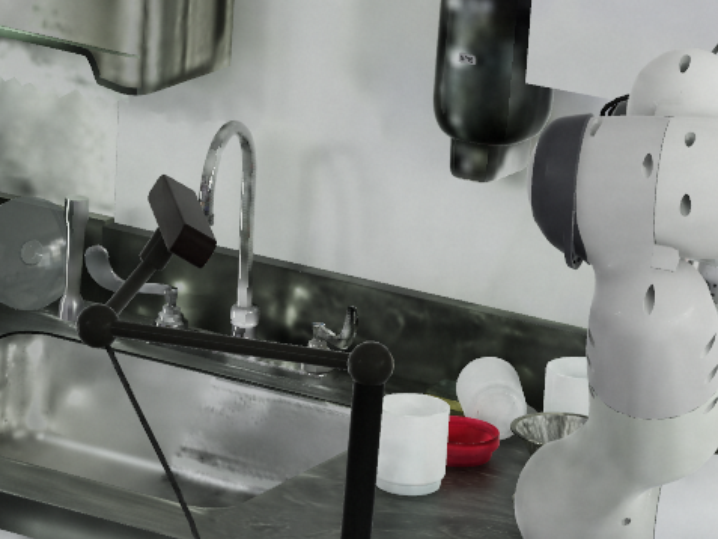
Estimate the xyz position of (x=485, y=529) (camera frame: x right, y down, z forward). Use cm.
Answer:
(13.0, 26.6, 387.5)

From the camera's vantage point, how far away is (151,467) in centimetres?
438.0

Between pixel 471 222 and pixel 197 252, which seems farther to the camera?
pixel 471 222

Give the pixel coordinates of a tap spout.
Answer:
(208,167)

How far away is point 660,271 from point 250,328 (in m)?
1.470

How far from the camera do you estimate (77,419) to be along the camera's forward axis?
14.519 feet

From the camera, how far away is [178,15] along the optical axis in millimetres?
4261

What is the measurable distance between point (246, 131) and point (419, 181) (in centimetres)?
20.8

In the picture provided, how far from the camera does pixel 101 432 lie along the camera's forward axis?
441.1cm

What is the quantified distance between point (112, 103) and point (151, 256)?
88.8 cm

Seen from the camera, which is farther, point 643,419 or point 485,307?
point 485,307

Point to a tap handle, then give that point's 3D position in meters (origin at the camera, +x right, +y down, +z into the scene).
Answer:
(319,331), at (-0.044, 0.071, 4.296)

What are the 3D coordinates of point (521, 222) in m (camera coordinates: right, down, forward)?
(0.183, -0.053, 4.242)

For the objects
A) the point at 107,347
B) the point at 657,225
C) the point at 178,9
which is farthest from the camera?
the point at 178,9

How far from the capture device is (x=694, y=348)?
293.1cm

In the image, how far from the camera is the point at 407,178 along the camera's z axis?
169.56 inches

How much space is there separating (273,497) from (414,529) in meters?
0.163

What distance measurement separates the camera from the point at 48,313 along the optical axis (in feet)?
14.745

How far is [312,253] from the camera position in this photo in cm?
439.6
